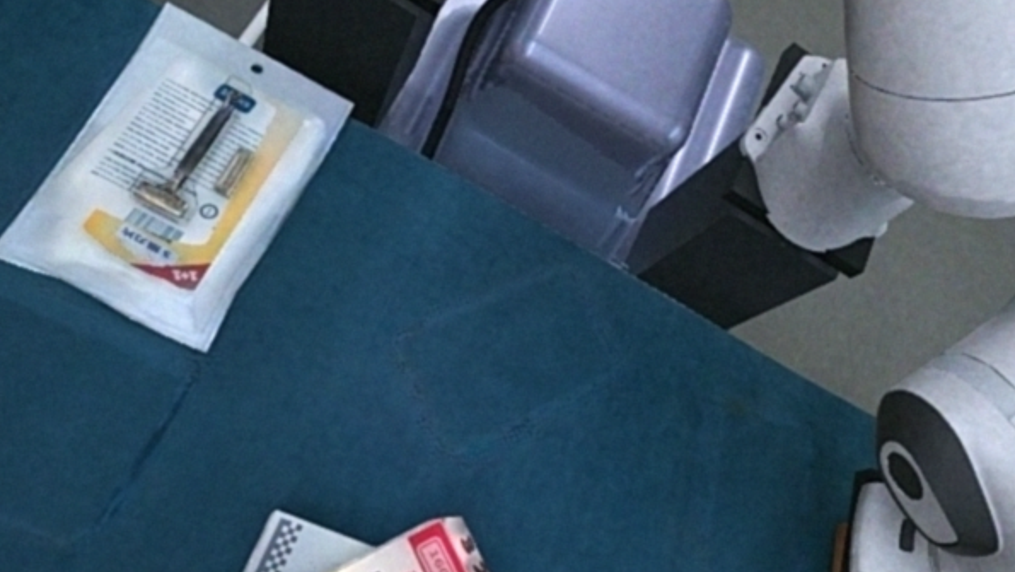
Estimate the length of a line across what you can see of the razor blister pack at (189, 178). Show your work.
Actual size: about 17.7 cm
Endpoints: (133, 266), (250, 84)
Apparent size = sqrt((250 - 133)^2 + (266 - 84)^2) = 216 px
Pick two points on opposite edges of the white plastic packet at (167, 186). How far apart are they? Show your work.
Actual size: about 24.8 cm
Endpoints: (98, 300), (252, 49)
Apparent size = sqrt((252 - 98)^2 + (300 - 49)^2) = 294 px
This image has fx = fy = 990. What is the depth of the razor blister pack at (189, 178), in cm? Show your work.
Distance = focal length * actual size / apparent size = 990 * 17.7 / 216 = 81.1 cm
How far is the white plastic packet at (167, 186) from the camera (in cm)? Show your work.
Distance = focal length * actual size / apparent size = 990 * 24.8 / 294 = 83.5 cm
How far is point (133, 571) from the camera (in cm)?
72.5
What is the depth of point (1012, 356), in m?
0.592
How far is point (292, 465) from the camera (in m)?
0.787
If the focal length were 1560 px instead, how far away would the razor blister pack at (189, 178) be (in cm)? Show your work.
Distance = focal length * actual size / apparent size = 1560 * 17.7 / 216 = 127.8 cm
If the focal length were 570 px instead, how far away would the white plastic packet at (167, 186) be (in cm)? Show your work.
Distance = focal length * actual size / apparent size = 570 * 24.8 / 294 = 48.1 cm
